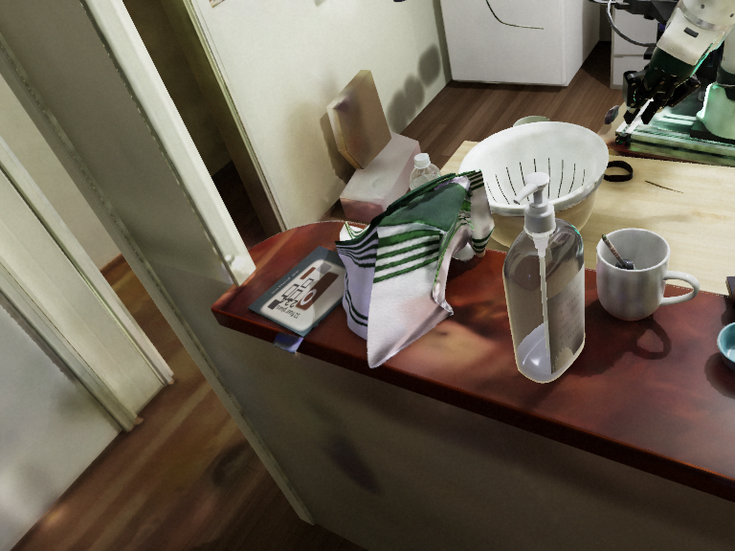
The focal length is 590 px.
Depth estimate for the white mug at pixel x=653, y=264, please.
I'd say 74.0 cm.

the depth at the clear pump bottle at pixel x=547, y=286?
Roughly 60.4 cm.

Has the spot at pixel x=59, y=4 got more than 100 cm of space between it and the camera? Reply YES or NO.
NO

distance camera the green striped towel at pixel x=376, y=266
Close to 75.5 cm.

Estimate the real-world distance between the white mug at pixel x=653, y=264 and the book at pixel x=304, y=304.
It comes to 49.7 cm.

Is the spot at pixel x=109, y=338 or the spot at pixel x=211, y=243 the nearer one?
The spot at pixel x=211, y=243 sits closer.

From where this photo was taken, how far away is the book at pixel x=304, y=304?
It's about 91.8 cm away.

Which one is more in the foreground, the spot at pixel x=595, y=179 or the spot at pixel x=648, y=215?
Should be the spot at pixel x=595, y=179.

